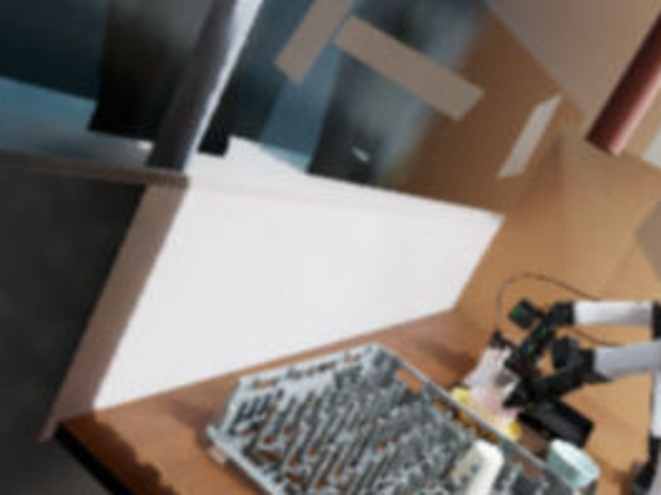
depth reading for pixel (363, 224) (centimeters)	129
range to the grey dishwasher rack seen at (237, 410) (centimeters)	99
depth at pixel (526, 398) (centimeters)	139
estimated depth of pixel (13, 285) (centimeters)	69
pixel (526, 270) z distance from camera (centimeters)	217
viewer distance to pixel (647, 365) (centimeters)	118
